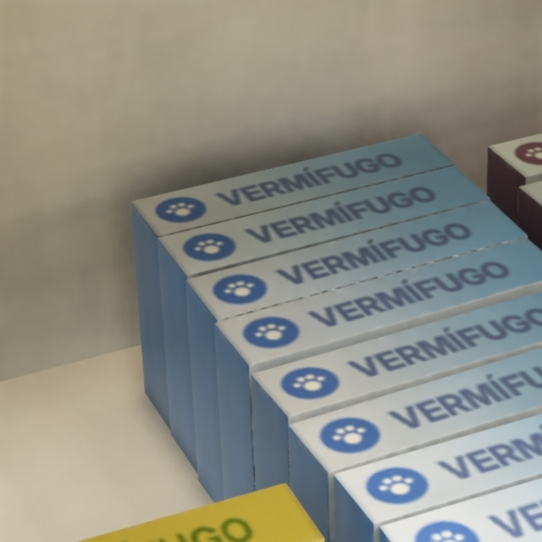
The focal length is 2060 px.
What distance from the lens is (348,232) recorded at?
552mm

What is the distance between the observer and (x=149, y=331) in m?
0.58

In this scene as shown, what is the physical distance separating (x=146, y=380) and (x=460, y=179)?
109 millimetres

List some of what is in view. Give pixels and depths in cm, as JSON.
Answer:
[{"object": "light blue box", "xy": [245, 190], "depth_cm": 57.4}]

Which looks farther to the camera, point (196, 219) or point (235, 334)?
point (196, 219)

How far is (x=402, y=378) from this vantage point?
0.49 metres

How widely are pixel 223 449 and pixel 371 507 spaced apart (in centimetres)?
9.1

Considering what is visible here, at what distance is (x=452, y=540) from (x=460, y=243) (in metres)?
0.12

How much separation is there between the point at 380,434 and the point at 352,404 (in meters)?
0.01

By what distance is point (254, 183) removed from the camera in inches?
22.73

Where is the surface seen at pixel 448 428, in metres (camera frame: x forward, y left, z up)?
(0.476, -0.041, -0.036)

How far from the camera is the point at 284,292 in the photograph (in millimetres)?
528

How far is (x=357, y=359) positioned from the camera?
1.643 ft

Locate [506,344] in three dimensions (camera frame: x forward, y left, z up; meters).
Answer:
(0.503, -0.058, -0.018)

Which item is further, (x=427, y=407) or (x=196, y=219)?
(x=196, y=219)

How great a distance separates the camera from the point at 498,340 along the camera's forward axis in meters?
0.51

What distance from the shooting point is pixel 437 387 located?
0.49 meters

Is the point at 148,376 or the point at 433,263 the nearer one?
the point at 433,263
